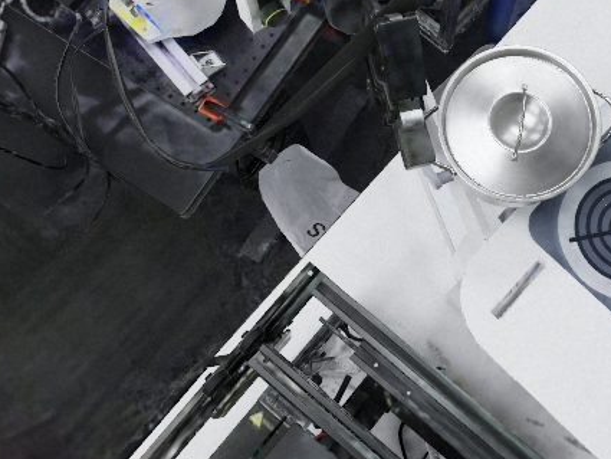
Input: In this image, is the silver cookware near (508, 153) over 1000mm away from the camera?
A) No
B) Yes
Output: A)
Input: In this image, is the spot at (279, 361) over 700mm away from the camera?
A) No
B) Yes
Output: A)
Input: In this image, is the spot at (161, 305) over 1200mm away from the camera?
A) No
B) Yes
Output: B)
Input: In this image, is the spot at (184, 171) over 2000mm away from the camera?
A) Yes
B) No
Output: B)
